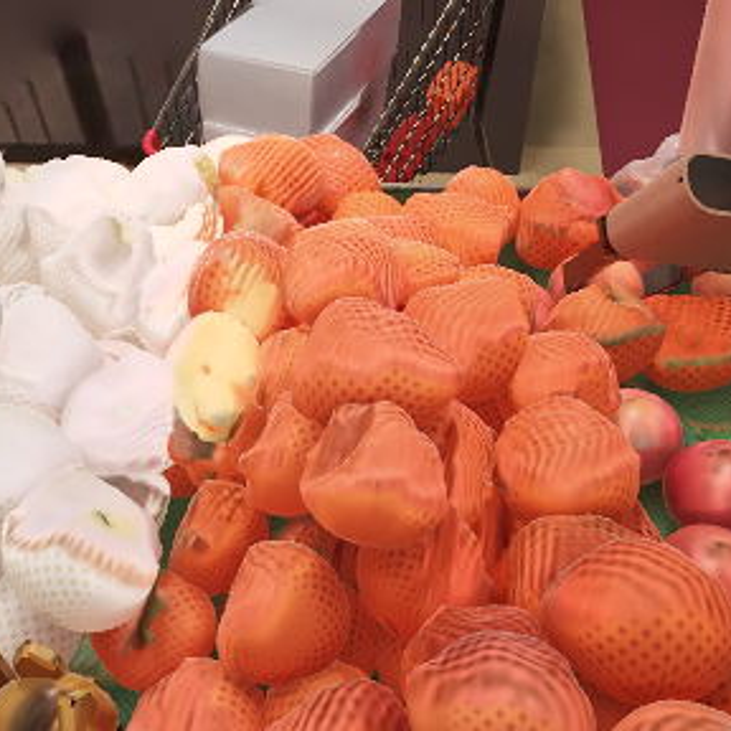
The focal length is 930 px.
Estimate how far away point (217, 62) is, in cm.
166.0
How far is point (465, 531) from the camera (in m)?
0.61
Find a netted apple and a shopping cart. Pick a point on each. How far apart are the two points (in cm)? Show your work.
Netted apple: at (661, 618), depth ≈ 47.3 cm
Shopping cart: at (478, 115), depth ≈ 192.1 cm
Gap across the image ≈ 69.1 cm
Depth gap = 192.1 − 47.3 = 144.8 cm
Total distance = √(gap across the image² + depth gap²) = √(69.1² + 144.8²) = 160.4 cm
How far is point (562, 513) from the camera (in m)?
0.60
